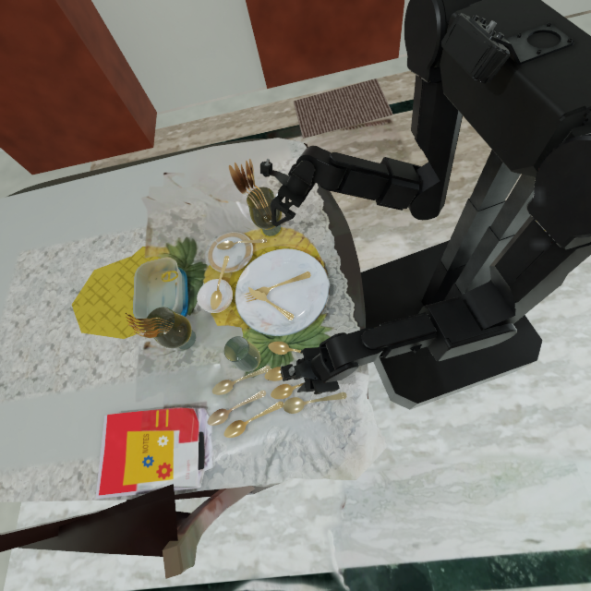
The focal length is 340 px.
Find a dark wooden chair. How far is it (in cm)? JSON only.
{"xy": [170, 532], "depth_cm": 56.4}
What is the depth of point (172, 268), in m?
1.019
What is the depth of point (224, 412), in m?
0.834
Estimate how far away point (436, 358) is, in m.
0.712
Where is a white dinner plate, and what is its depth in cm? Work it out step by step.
Position in the image: (280, 269)
Opposite edges: (235, 292), (329, 292)
Apparent span = 329 - 235 = 94 px
Physical span ≈ 26.4 cm
Depth = focal length · physical span / apparent span = 340 · 26.4 / 94 = 95.5 cm
